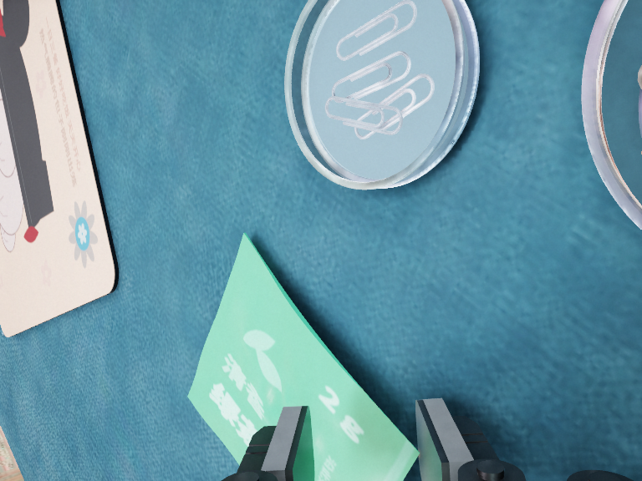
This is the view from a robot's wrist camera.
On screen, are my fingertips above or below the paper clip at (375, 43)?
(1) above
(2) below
2
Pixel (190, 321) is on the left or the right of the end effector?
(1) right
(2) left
2
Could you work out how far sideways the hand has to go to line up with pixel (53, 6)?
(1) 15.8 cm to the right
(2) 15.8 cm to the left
2
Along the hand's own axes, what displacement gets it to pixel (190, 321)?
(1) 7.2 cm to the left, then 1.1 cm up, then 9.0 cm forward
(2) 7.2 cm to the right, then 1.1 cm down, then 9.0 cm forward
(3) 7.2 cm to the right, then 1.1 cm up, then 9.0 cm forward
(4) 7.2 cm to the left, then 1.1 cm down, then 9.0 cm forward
1
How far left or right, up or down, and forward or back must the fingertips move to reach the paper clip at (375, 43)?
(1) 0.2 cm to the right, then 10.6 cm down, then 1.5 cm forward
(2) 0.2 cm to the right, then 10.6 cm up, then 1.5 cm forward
2
